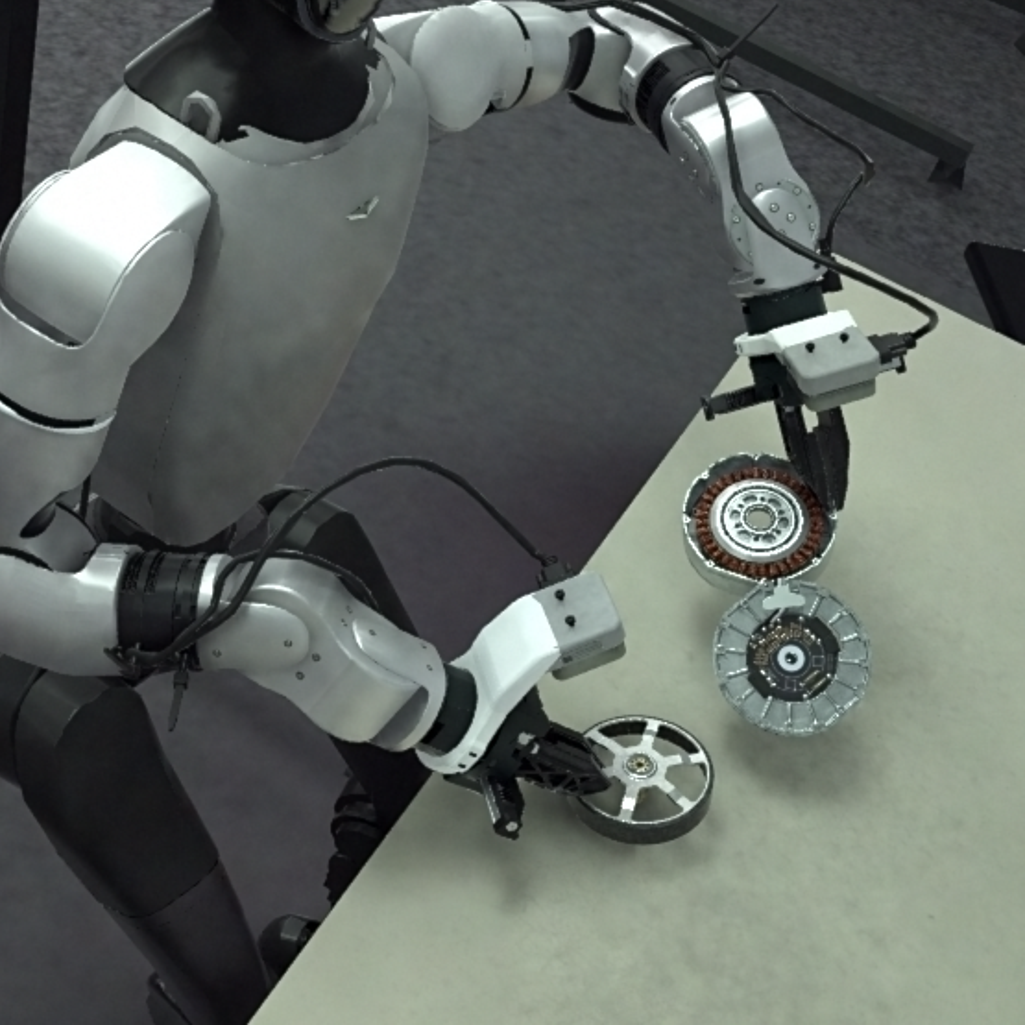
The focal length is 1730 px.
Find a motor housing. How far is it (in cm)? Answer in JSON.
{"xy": [759, 665], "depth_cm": 103.9}
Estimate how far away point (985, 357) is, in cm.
145.9
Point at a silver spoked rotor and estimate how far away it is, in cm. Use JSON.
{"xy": [621, 828], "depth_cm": 97.0}
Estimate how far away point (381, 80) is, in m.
0.947
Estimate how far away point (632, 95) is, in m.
1.103
